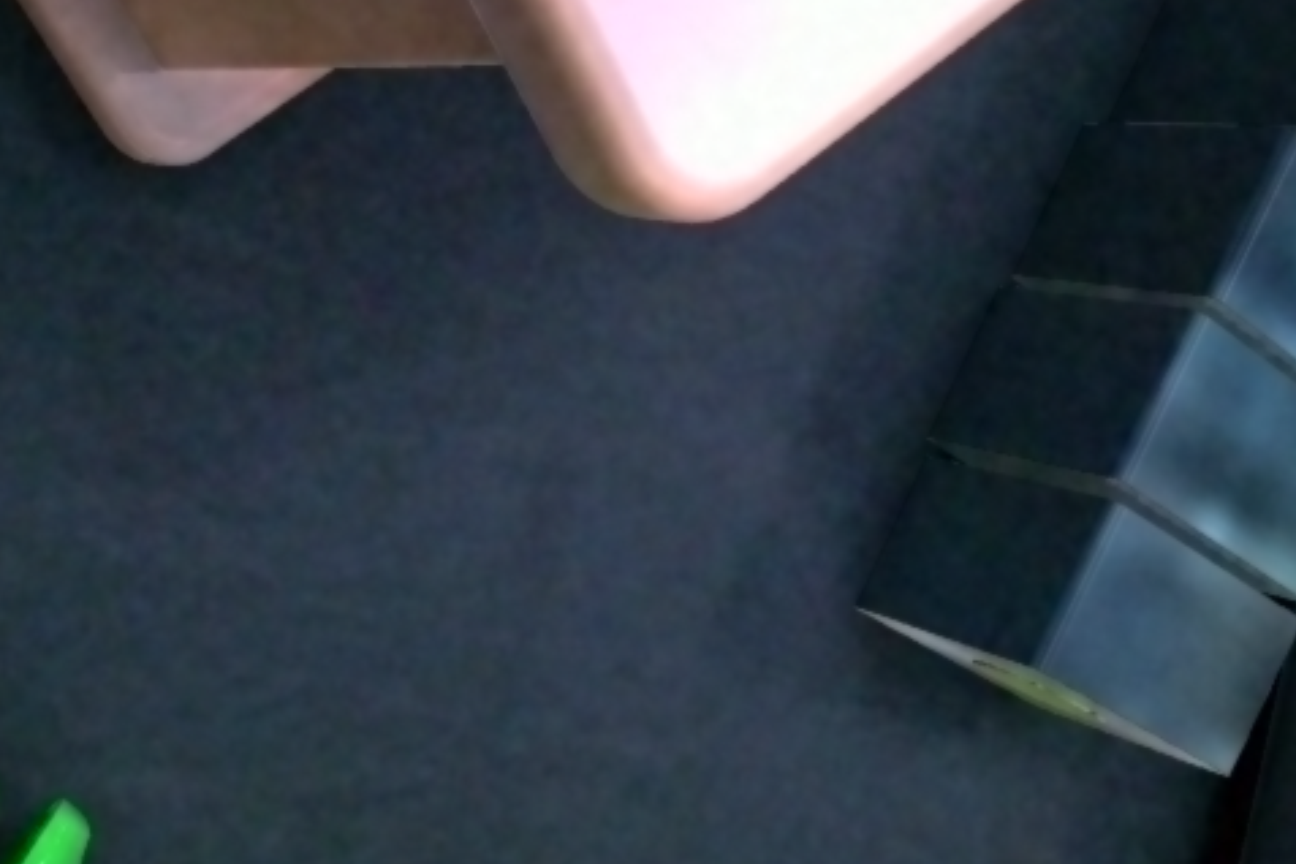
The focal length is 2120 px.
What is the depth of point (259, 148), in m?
0.219
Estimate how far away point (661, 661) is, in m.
0.260
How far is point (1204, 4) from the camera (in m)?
0.266
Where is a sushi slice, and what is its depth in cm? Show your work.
Position in the image: (1006, 563)
Edges: (896, 518), (1268, 694)
Apparent span = sqrt((1268 - 896)^2 + (694 - 518)^2) = 412 px
Physical span: about 5.1 cm
Distance from the camera = focal length * physical span / apparent span = 2120 * 5.1 / 412 = 26.2 cm
